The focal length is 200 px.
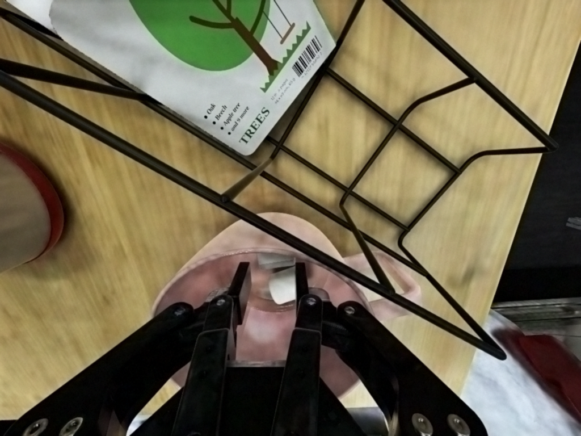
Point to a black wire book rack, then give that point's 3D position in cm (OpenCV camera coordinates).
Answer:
(248, 217), at (-1.3, 0.0, 6.3)

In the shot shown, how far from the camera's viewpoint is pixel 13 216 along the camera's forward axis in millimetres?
142

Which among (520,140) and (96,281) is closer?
(520,140)

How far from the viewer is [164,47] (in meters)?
0.09

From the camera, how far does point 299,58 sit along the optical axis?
121mm

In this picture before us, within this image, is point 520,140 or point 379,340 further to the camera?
point 520,140

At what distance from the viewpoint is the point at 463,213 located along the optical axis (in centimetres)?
18.0

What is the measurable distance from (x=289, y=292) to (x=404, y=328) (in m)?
0.15

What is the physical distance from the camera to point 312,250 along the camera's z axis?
2.67 inches

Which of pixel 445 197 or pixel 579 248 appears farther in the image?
pixel 579 248

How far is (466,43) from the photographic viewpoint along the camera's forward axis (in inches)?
5.47

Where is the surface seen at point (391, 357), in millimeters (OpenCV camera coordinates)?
(38, 52, 76)

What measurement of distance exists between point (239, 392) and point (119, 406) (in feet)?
0.17

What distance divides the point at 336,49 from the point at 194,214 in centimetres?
16.4

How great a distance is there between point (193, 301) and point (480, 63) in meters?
0.27

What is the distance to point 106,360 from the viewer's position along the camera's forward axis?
0.249 feet

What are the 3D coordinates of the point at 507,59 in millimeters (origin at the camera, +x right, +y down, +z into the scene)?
(151, -110, 142)

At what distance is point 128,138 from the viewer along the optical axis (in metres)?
0.16
